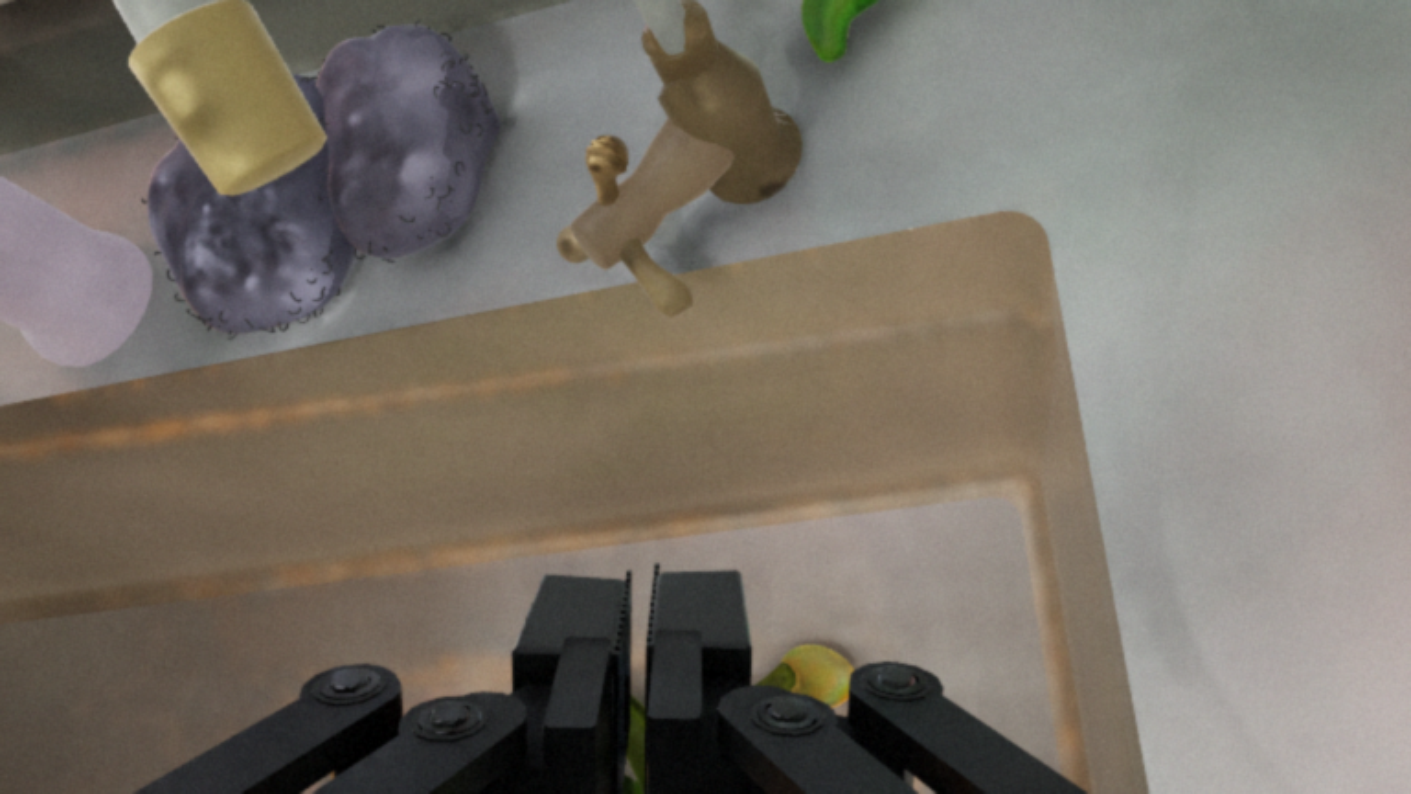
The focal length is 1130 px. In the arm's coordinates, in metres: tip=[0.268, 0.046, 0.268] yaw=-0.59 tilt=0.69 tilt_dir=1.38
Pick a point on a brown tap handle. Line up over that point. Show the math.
Brown tap handle: pixel (640, 261)
Going straight down, the gripper lands at: (968, 772)
Gap right in the picture ≈ -0.052 m
Gap up in the picture ≈ 0.115 m
Picture right, in the arm's axes = (cos(yaw), sin(yaw)) = (cos(-0.59), sin(-0.59)) = (0.831, -0.556)
Picture up, in the arm's axes = (-sin(yaw), cos(yaw)) = (0.556, 0.831)
Move = gap right * picture right + gap up * picture up = -0.052 * (0.831, -0.556) + 0.115 * (0.556, 0.831) = (0.021, 0.124) m
Goal = tip + move = (0.268, 0.046) + (0.021, 0.124) = (0.289, 0.170) m
Distance to move = sqrt(0.021^2 + 0.124^2) = 0.126 m
Lined up before the move (within 0.02 m)? 0.126 >= 0.02, so no
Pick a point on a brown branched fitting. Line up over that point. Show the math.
Brown branched fitting: pixel (713, 83)
Going straight down, the gripper lands at: (968, 772)
Gap right in the picture ≈ -0.027 m
Gap up in the picture ≈ 0.153 m
Picture right, in the arm's axes = (cos(yaw), sin(yaw)) = (cos(-0.59), sin(-0.59)) = (0.831, -0.556)
Picture up, in the arm's axes = (-sin(yaw), cos(yaw)) = (0.556, 0.831)
Move = gap right * picture right + gap up * picture up = -0.027 * (0.831, -0.556) + 0.153 * (0.556, 0.831) = (0.063, 0.142) m
Goal = tip + move = (0.268, 0.046) + (0.063, 0.142) = (0.331, 0.188) m
Distance to move = sqrt(0.063^2 + 0.142^2) = 0.155 m
Lined up before the move (within 0.02 m)? 0.155 >= 0.02, so no
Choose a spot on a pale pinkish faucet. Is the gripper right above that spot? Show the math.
Pale pinkish faucet: pixel (61, 306)
Going straight down, the gripper lands at: (968, 772)
Gap right in the picture ≈ -0.248 m
Gap up in the picture ≈ 0.133 m
Picture right, in the arm's axes = (cos(yaw), sin(yaw)) = (cos(-0.59), sin(-0.59)) = (0.831, -0.556)
Picture up, in the arm's axes = (-sin(yaw), cos(yaw)) = (0.556, 0.831)
Move = gap right * picture right + gap up * picture up = -0.248 * (0.831, -0.556) + 0.133 * (0.556, 0.831) = (-0.132, 0.248) m
Goal = tip + move = (0.268, 0.046) + (-0.132, 0.248) = (0.136, 0.294) m
Distance to move = sqrt((-0.132)^2 + 0.248^2) = 0.281 m
Lined up (within 0.02 m)? 0.281 >= 0.02, so no
